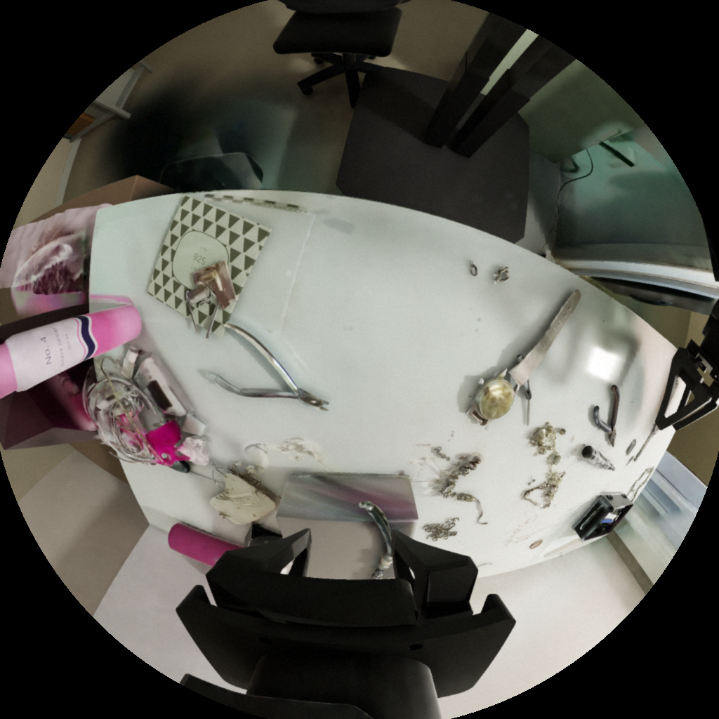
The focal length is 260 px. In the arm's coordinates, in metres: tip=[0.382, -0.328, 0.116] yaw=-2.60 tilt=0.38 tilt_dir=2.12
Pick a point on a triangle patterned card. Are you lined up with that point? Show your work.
Triangle patterned card: at (218, 232)
Spot straight below the gripper: (353, 453)
Gap right in the image: about -0.103 m
Gap up in the image: about 0.194 m
Image right, in the arm's axes = (cos(yaw), sin(yaw)) = (cos(-2.60), sin(-2.60)) = (-0.857, -0.516)
Image up, in the arm's axes = (-sin(yaw), cos(yaw)) = (0.516, -0.857)
Move = gap right * image right + gap up * image up = -0.103 * (-0.857, -0.516) + 0.194 * (0.516, -0.857) = (0.188, -0.113) m
New position = tip + move = (0.382, -0.328) + (0.188, -0.113) = (0.570, -0.441) m
Length of the move = sqrt(0.188^2 + (-0.113)^2) = 0.219 m
Lined up (within 0.02 m)? 0.219 >= 0.02, so no
